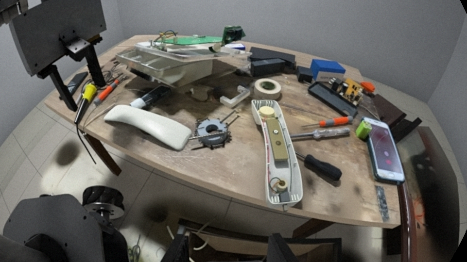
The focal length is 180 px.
| required lateral move for the dark grey phone case seen at x=340, y=106 | right |
| jaw tip to the smartphone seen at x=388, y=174 distance (centimetres) | 32 |
| the spot at pixel x=233, y=39 left-right relation to gripper | right |
| Cam-frame fingertip up/down to face the dark grey phone case seen at x=340, y=106 | up |
